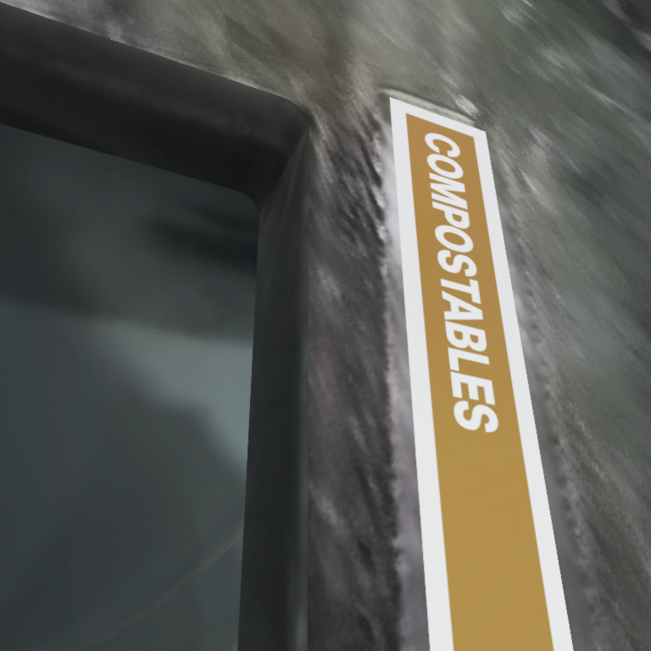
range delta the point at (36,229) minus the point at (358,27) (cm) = 8.1
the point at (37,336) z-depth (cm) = 32.7
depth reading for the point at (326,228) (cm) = 16.7
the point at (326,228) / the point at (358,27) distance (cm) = 8.0
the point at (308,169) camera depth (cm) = 17.4
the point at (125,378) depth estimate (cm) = 34.6
